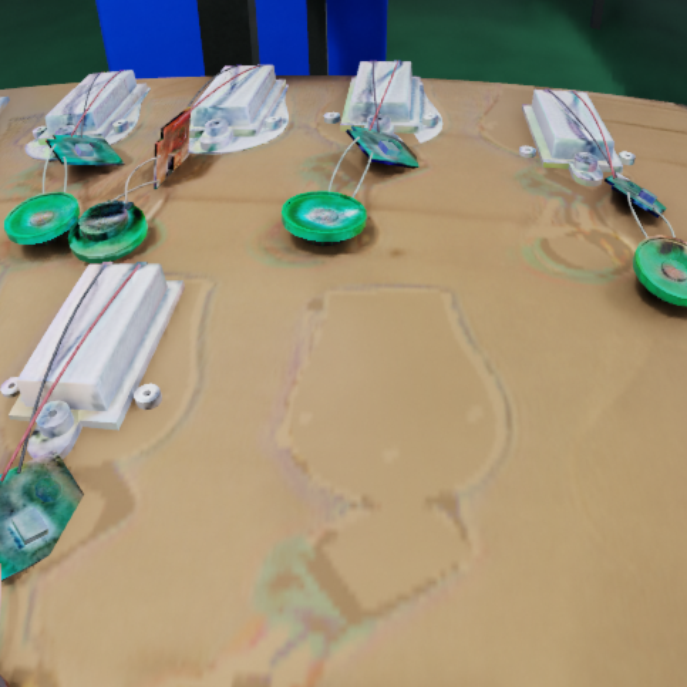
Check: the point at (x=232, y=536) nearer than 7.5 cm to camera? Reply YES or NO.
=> NO
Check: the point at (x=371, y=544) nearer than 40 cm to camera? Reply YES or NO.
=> YES
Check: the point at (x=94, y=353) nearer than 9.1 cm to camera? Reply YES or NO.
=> NO
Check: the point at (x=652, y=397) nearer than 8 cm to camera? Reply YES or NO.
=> NO
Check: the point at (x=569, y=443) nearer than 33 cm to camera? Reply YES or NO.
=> YES
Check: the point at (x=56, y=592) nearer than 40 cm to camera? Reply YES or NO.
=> YES
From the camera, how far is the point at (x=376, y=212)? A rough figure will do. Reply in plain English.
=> The camera is 27 cm from the point at (x=376, y=212).
